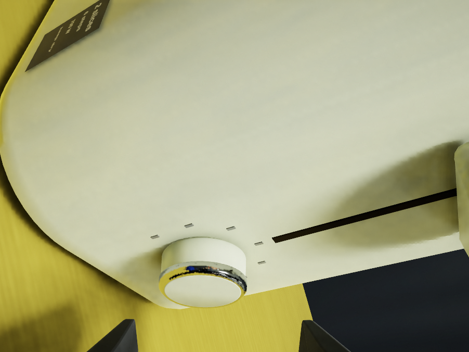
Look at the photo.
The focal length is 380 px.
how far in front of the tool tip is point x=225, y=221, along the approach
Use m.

0.010 meters

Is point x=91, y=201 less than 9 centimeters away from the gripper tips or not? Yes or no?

Yes

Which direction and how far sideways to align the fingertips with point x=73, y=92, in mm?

Left 38 millimeters

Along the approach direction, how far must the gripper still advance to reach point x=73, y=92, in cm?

1.5 centimeters

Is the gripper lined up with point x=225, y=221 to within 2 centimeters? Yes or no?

No

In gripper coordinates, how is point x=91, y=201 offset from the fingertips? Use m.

Left 0.036 meters, up 0.039 meters, forward 0.009 meters

